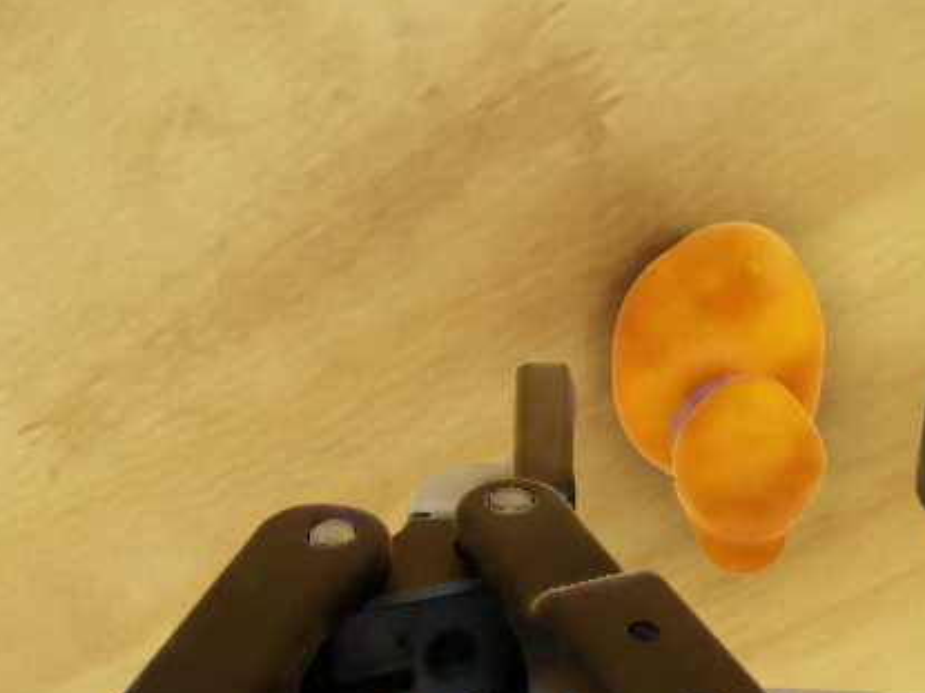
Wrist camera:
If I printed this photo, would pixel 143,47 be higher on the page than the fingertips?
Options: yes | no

yes

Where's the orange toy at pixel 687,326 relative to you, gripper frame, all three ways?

Left: 0in; up: 0in; forward: 1in.

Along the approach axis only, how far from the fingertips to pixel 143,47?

2in.

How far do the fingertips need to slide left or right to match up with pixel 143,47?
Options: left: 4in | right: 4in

left: 4in

